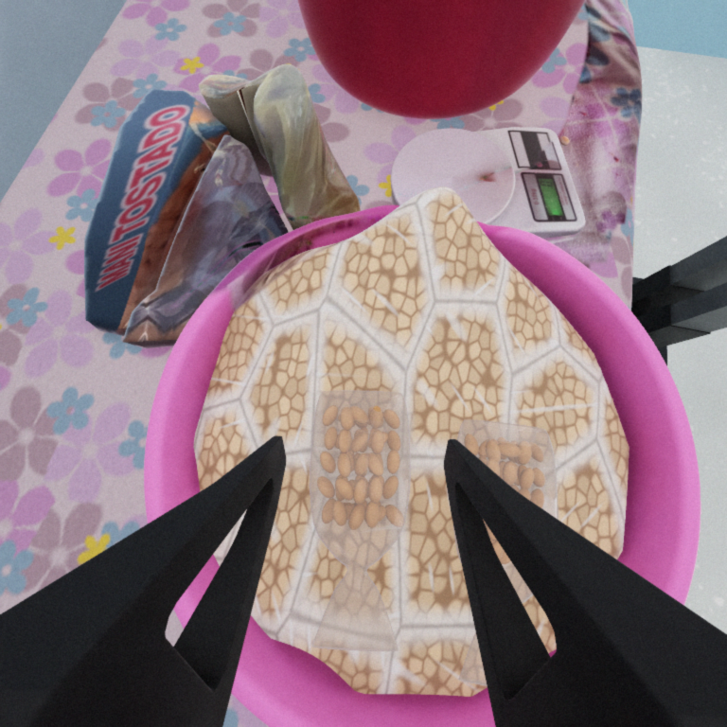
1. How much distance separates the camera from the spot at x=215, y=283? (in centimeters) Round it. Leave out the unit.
28
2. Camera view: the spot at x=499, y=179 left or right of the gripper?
right
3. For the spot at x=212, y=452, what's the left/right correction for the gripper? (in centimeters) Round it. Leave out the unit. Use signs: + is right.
-11
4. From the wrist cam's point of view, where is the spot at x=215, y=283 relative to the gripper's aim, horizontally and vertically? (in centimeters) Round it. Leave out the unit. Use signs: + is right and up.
(-16, 1)
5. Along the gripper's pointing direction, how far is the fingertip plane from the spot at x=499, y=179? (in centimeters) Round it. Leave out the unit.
31
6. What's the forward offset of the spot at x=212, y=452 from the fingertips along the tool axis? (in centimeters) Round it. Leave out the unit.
6
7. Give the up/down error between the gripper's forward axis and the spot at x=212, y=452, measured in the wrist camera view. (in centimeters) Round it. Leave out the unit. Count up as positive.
-7
